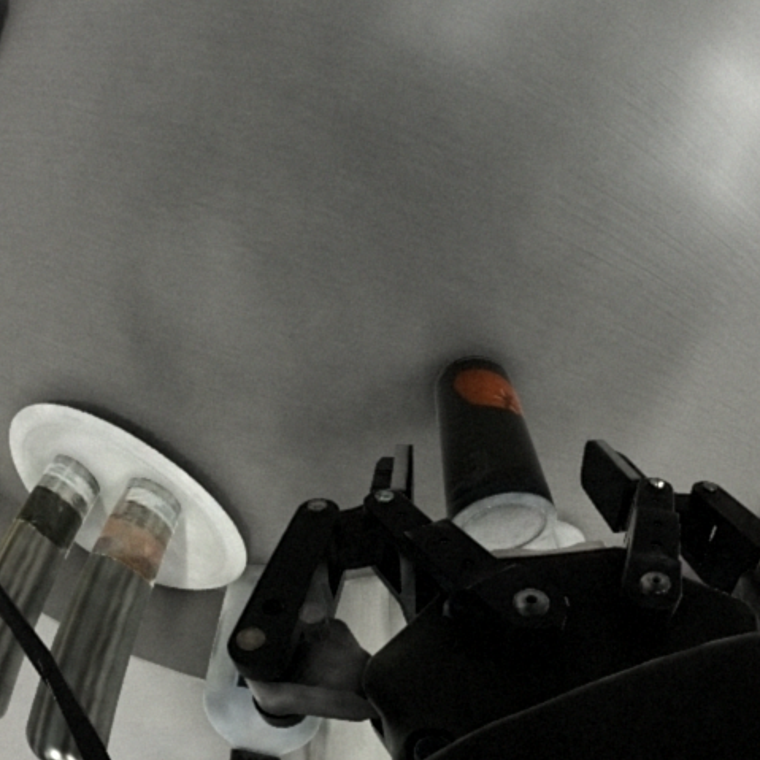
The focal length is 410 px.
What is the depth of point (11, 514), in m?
0.268
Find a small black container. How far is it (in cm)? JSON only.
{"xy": [468, 397], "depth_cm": 17.7}
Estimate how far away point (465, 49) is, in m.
0.127
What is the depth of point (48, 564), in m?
0.176
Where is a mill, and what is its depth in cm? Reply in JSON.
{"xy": [149, 533], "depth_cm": 22.0}
